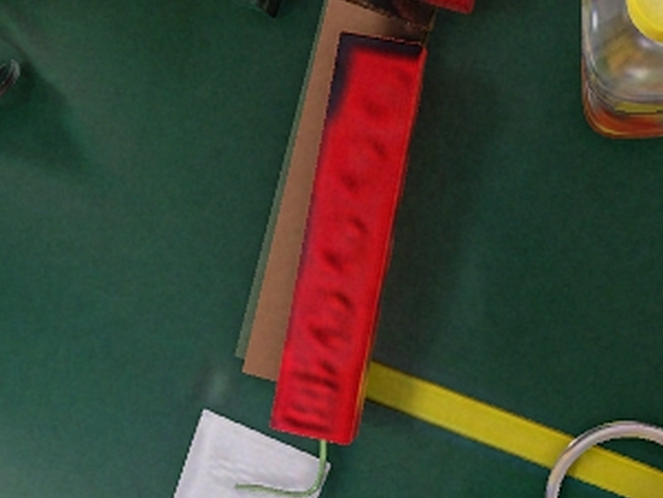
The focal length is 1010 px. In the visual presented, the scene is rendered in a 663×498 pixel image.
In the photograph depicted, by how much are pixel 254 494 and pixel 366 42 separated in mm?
263

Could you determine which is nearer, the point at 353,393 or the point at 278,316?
the point at 353,393

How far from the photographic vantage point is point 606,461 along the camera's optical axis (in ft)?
1.767

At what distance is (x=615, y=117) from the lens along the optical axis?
47.6 cm

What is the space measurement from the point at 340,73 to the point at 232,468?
234 millimetres

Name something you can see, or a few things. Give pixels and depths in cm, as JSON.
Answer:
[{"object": "white ring", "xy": [655, 435], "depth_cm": 52.2}]

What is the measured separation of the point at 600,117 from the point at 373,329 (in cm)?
15.8

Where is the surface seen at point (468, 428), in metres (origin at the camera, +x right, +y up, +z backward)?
(0.076, -0.100, -0.557)

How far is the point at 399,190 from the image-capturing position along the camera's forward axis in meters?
0.528

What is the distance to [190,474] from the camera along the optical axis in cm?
59.5

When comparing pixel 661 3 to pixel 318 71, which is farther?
pixel 318 71

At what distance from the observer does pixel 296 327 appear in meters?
0.530

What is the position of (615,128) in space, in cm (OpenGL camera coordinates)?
(14.0, 6.0, -49.4)

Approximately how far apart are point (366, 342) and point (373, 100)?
0.124m

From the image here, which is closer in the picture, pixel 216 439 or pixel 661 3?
pixel 661 3

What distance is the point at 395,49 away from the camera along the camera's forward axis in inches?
20.24

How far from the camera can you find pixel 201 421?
592 mm

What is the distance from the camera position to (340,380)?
525 mm
